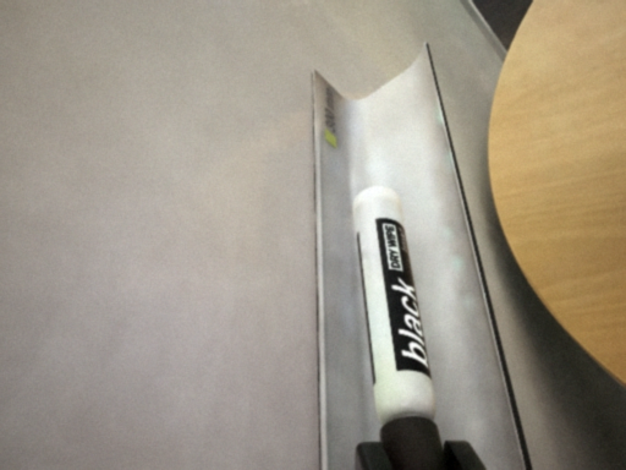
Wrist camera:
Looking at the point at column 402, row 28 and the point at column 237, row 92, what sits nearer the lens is the point at column 237, row 92.
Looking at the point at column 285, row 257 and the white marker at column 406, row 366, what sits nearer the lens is the white marker at column 406, row 366.
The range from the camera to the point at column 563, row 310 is 0.442 m.
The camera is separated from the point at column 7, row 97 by 0.164 m.
